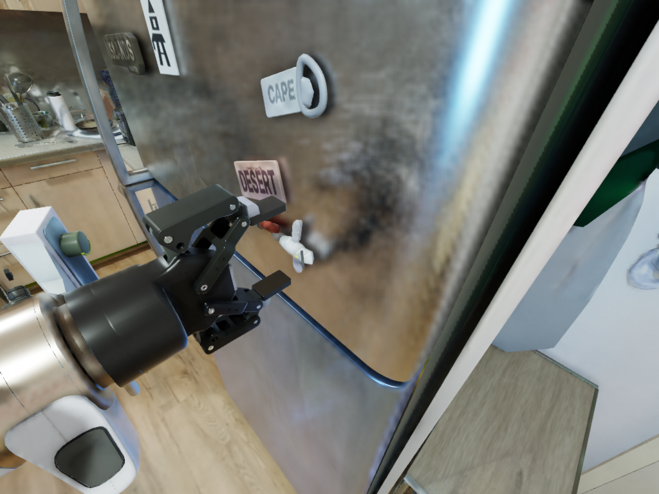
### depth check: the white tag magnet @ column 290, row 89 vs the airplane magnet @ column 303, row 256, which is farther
The airplane magnet

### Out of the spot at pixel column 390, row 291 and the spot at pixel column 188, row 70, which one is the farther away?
The spot at pixel column 188, row 70

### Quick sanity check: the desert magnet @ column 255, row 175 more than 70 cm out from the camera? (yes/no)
No

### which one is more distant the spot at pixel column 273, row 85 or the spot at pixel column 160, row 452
The spot at pixel column 160, row 452

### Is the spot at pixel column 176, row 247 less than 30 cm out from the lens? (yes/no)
Yes

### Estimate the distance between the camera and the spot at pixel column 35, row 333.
15.5 cm

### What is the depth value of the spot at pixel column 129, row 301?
18.3 cm

